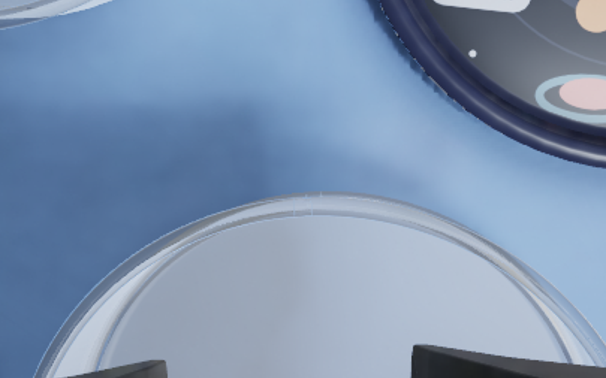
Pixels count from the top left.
Operator: the depth at pixel (566, 75)?
Robot: The depth of pixel (566, 75) is 17.5 centimeters.
Operator: Let me know whether pixel (600, 293) is farther from the camera than 10 centimeters. Return a boolean.
Robot: True
Operator: How far away does pixel (115, 27) sit from the point where this was shot?
Robot: From the lens, pixel (115, 27) is about 18.4 centimeters away.
Operator: what's the real distance pixel (115, 27) to pixel (126, 366)
Robot: Straight-line distance, pixel (115, 27) to pixel (126, 366): 9.2 centimeters.
Operator: Tell me which of pixel (183, 142) and pixel (126, 366) sits nearer to the lens.
Robot: Looking at pixel (183, 142) and pixel (126, 366), what sits nearer the lens is pixel (126, 366).
Operator: Please tell me the depth of pixel (11, 199) as seen from the camera.
Robot: Relative to the camera, pixel (11, 199) sits at a depth of 19.2 centimeters.
Operator: Estimate how far from the lens pixel (594, 277) is.
Robot: From the lens, pixel (594, 277) is about 18.3 centimeters away.
Operator: how far is it pixel (594, 277) to pixel (566, 75)
Robot: Measured in 3D, the distance from pixel (594, 277) to pixel (566, 75) is 4.5 centimeters.
